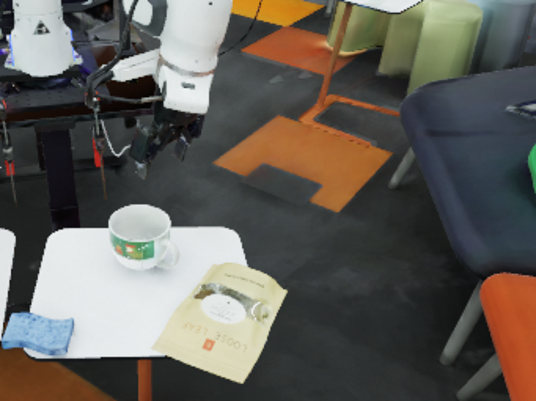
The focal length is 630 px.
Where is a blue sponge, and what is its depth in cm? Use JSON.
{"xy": [36, 334], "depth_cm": 106.5}
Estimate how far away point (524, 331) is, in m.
1.377
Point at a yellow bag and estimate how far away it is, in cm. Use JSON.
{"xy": [211, 337], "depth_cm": 108.0}
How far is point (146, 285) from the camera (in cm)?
120.4
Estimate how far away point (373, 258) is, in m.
2.292
